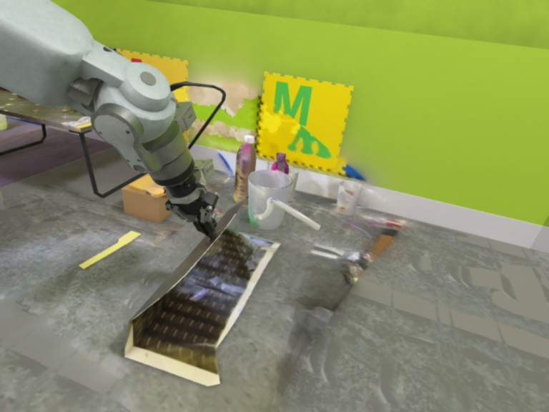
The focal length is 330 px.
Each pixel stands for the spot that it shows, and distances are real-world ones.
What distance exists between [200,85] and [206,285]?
44.3 cm

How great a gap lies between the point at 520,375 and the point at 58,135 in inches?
67.36

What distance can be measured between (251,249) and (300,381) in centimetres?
36.6

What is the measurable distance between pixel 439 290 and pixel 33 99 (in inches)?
33.88

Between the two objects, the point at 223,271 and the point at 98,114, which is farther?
the point at 223,271

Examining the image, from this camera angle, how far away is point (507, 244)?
1.028 m

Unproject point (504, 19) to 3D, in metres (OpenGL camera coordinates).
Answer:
(0.574, 0.465, -0.817)

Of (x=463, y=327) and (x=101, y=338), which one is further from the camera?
(x=463, y=327)

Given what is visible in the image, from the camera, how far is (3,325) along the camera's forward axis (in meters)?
0.576

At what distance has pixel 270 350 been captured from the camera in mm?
594

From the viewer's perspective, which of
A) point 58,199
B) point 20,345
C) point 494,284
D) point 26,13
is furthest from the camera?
point 58,199

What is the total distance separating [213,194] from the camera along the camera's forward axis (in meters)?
0.551

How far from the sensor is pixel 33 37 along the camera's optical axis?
0.320m

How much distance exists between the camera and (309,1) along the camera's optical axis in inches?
37.01

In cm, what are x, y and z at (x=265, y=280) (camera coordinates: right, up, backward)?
(-2.1, -17.1, -75.6)

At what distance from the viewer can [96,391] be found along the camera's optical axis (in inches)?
19.51

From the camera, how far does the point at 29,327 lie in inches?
22.73
